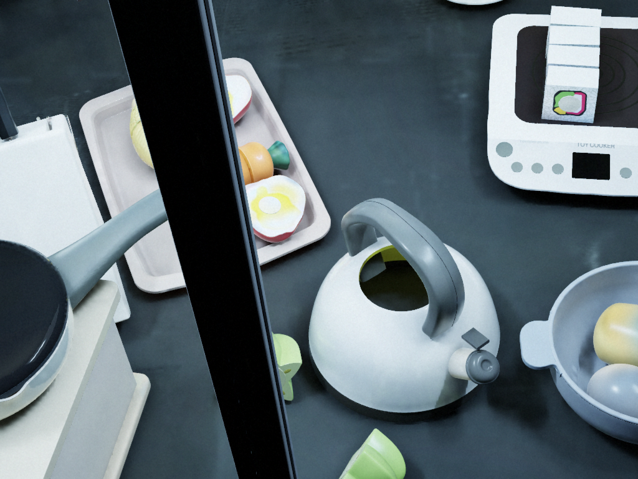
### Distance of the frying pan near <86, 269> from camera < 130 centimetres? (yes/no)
Yes

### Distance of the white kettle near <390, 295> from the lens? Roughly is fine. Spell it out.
Seventy-four centimetres

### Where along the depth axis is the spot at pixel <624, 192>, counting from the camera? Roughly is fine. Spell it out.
Seventy-six centimetres

